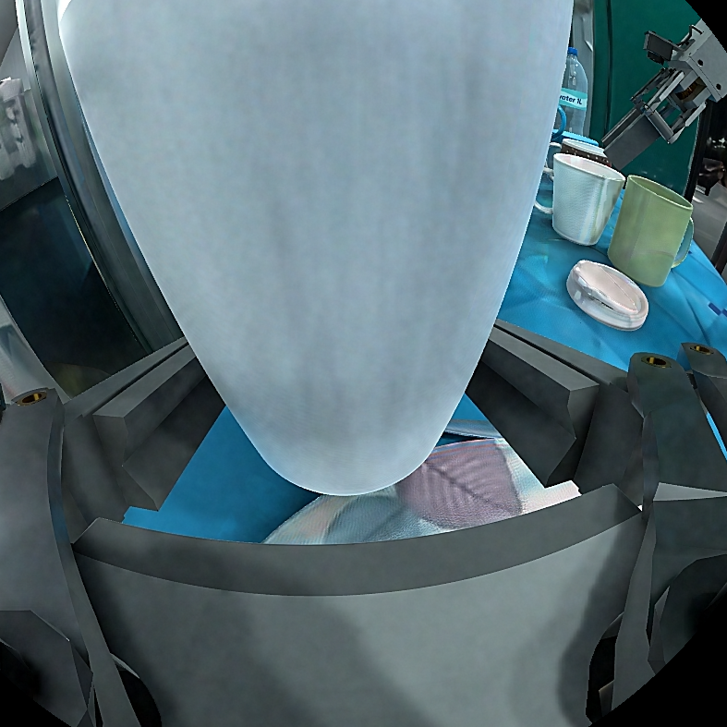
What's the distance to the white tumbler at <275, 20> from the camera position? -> I'd estimate 13 mm.
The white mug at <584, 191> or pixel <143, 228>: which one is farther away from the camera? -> That's the white mug at <584, 191>.
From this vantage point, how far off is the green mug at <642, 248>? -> Somewhere near 233 mm.
